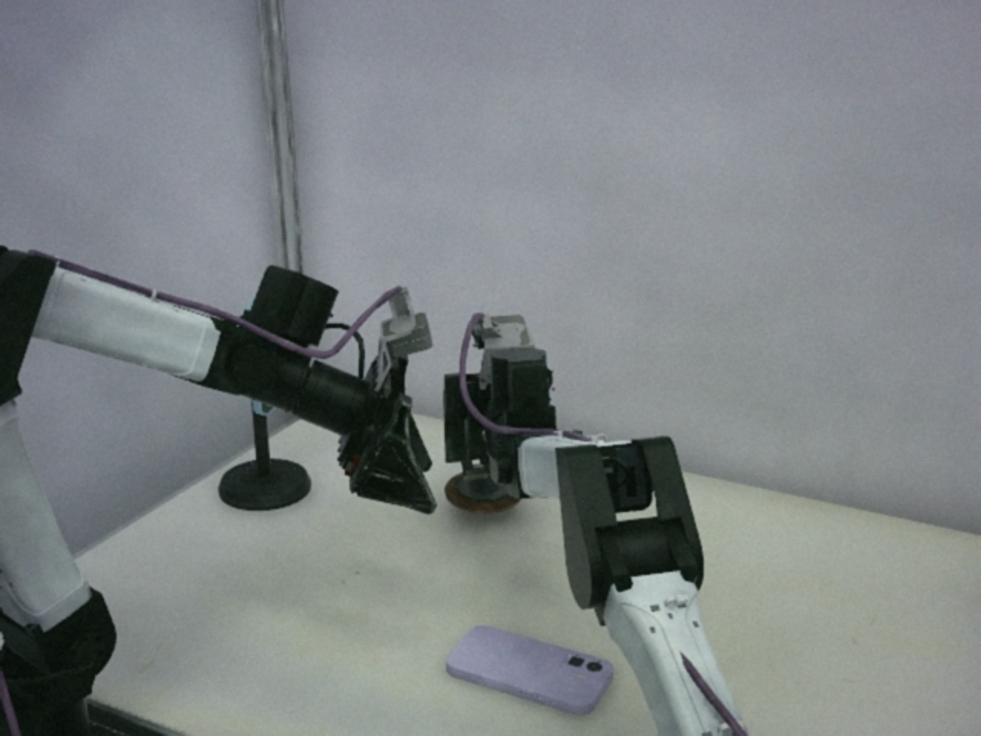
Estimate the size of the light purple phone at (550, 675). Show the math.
Real size ≈ 15.5 cm
Edges: (453, 648), (605, 691)
Size in pixels = √((605 - 453)² + (691 - 648)²) = 158 px
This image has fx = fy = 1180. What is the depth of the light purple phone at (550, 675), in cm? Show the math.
Depth = focal length × real size / size in pixels = 1180 × 15.5 / 158 = 115.8 cm
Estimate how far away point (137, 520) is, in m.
1.445
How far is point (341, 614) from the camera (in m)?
1.218
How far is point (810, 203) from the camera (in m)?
1.339
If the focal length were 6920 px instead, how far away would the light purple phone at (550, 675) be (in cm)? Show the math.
Depth = focal length × real size / size in pixels = 6920 × 15.5 / 158 = 678.9 cm
